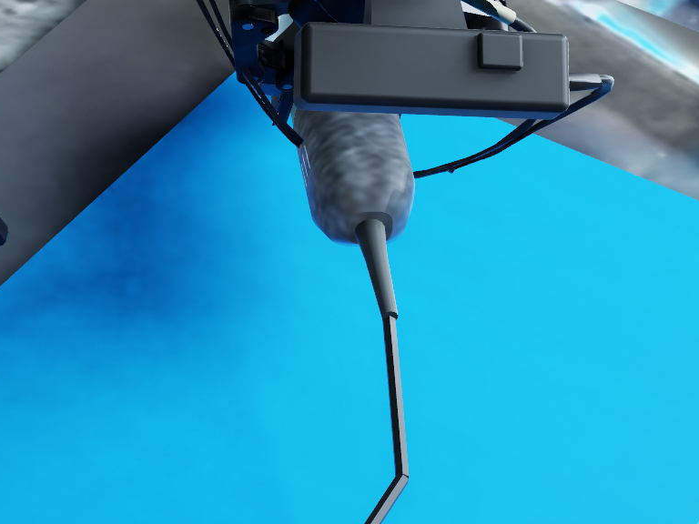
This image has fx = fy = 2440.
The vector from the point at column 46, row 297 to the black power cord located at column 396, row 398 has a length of 0.7 ft.
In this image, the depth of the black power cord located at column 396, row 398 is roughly 3.7 ft.
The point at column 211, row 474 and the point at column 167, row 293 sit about 0.4 ft from each other.
